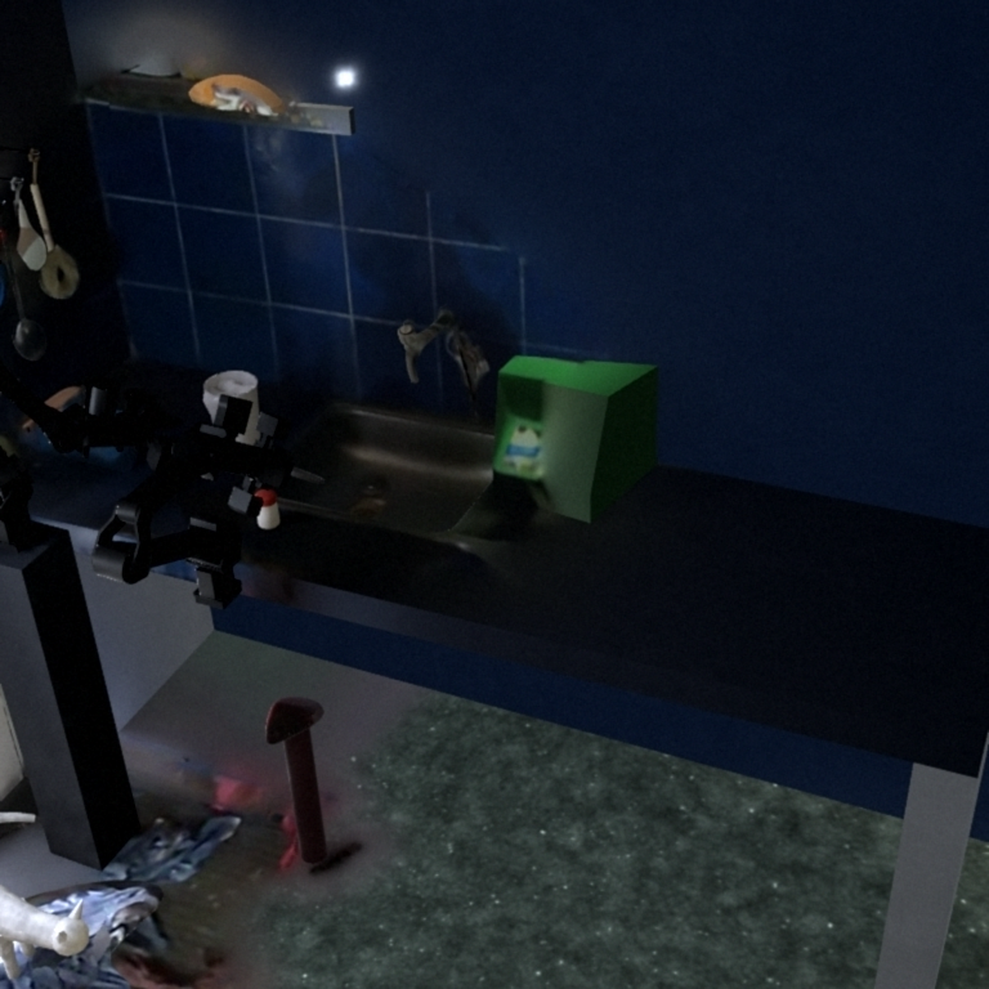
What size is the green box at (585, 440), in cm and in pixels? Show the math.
Real size ≈ 33.3 cm
Opposite edges: (494, 435), (656, 445)
Size in the image = sqrt((656 - 494)^2 + (445 - 435)^2) = 162 px
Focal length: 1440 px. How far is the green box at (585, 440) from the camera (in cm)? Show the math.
Distance = focal length * real size / size in the image = 1440 * 33.3 / 162 = 296.0 cm
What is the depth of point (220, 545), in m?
2.498
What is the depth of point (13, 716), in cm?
295.6
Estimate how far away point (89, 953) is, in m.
2.908
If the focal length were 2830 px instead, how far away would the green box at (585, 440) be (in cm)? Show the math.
Distance = focal length * real size / size in the image = 2830 * 33.3 / 162 = 581.7 cm
